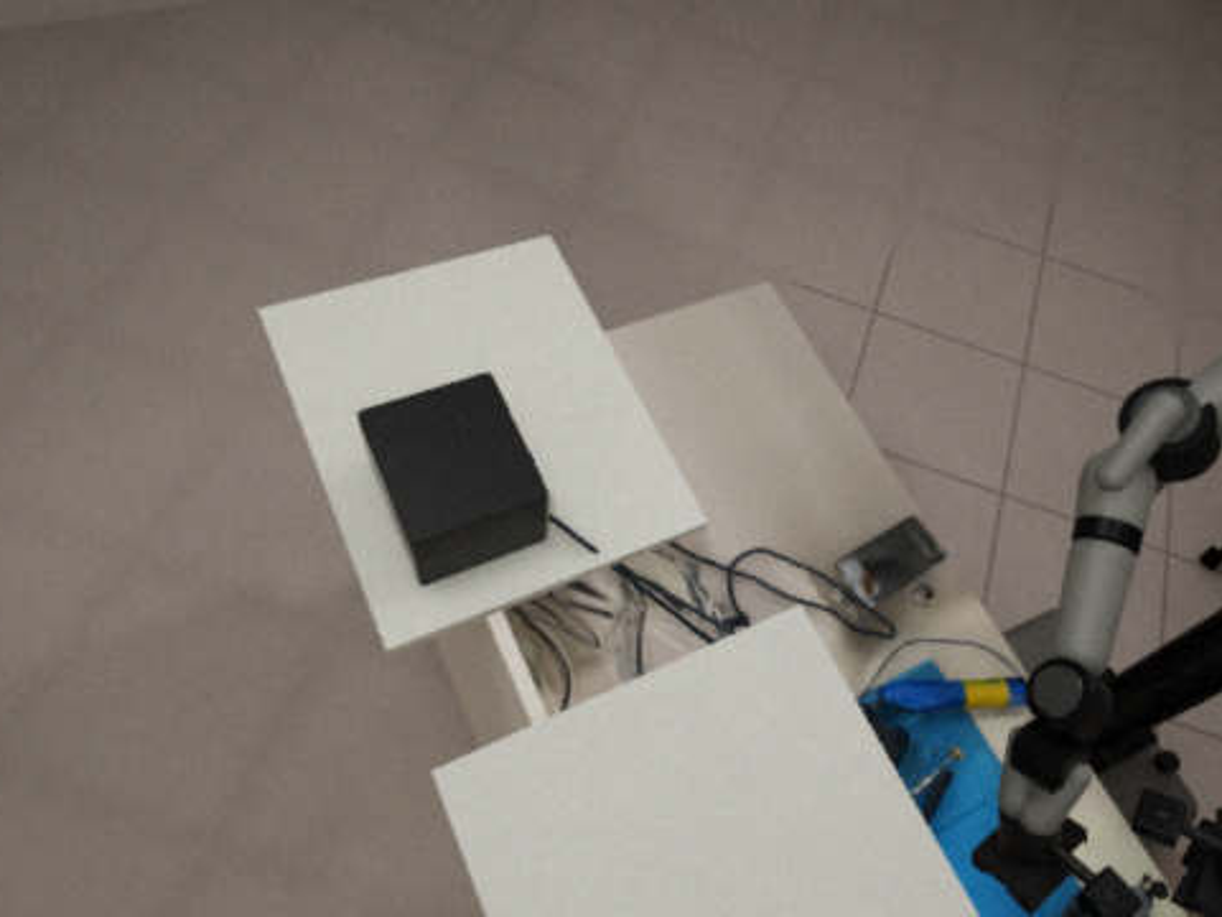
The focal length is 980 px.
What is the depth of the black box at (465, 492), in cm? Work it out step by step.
Real size ~ 17.4 cm
Opposite edges: (424, 390), (492, 560)
Apparent size = sqrt((492 - 424)**2 + (560 - 390)**2) = 183 px
Depth = focal length * real size / apparent size = 980 * 17.4 / 183 = 93.2 cm
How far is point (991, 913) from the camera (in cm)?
108.9
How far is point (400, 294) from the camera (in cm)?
109.4
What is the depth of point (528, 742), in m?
0.87
